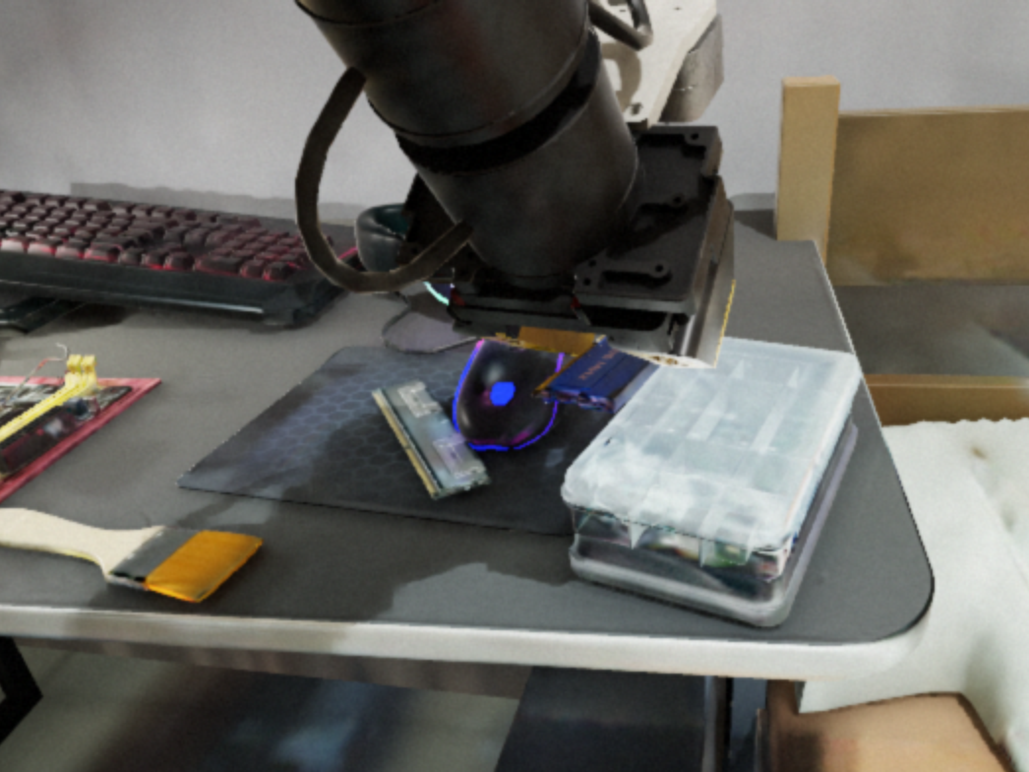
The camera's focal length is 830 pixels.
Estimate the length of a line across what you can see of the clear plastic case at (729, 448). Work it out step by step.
Actual span ≈ 9.0 cm
Opposite edges: (616, 417), (821, 473)
Apparent span = √((821 − 616)² + (473 − 417)²) = 213 px
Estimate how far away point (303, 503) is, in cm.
40.9
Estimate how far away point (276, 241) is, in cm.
69.0
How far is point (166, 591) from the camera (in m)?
0.351
